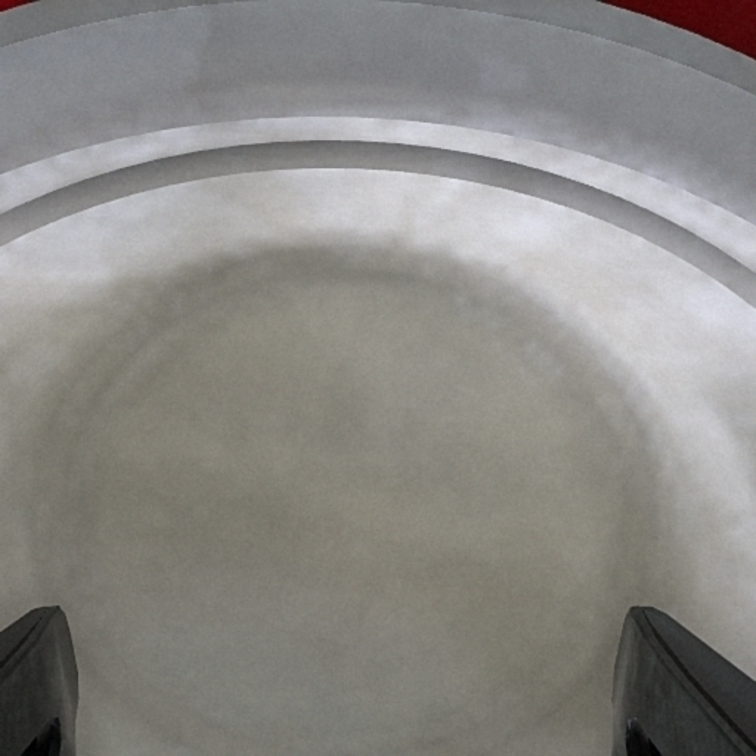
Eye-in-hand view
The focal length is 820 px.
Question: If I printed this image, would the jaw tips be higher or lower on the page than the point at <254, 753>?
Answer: Higher

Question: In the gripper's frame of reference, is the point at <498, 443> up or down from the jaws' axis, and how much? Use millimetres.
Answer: Up: 6 mm

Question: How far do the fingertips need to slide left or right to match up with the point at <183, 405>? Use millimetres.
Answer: Left: 24 mm

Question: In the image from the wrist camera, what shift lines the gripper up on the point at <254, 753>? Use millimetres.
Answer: Left: 17 mm and down: 53 mm

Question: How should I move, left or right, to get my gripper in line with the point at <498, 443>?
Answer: Right

